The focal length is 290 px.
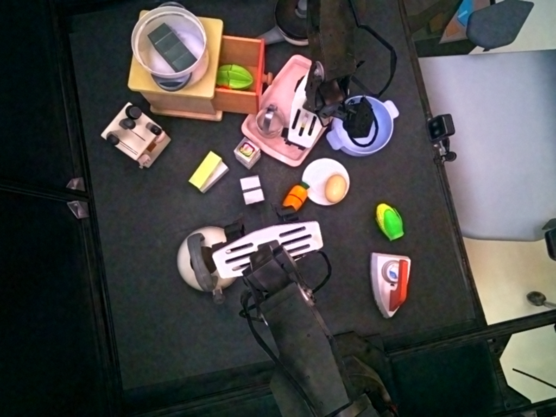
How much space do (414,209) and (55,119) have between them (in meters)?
0.745

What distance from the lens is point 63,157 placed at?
567 mm

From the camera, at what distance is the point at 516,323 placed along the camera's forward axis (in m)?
0.588

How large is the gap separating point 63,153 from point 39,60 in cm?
17.8

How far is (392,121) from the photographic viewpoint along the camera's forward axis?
58.3 centimetres

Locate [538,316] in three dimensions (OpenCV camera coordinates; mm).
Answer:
(532, 220, 596)

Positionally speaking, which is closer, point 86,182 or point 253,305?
point 253,305

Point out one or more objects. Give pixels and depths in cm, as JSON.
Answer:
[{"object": "dark rectangular block", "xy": [169, 40], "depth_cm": 47.7}]

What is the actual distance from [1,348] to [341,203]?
57.4 cm

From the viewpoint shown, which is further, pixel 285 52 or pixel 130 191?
pixel 285 52

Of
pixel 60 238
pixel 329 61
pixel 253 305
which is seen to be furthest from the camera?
pixel 60 238

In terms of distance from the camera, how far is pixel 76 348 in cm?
49.4

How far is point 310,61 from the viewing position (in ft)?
2.082

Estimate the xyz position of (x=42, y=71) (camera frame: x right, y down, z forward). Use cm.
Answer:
(-44.8, -25.9, 55.3)

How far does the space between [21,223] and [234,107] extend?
40.3cm

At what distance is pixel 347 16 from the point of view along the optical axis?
0.351m

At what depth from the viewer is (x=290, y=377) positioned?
23.7 centimetres

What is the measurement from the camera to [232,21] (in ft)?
2.130
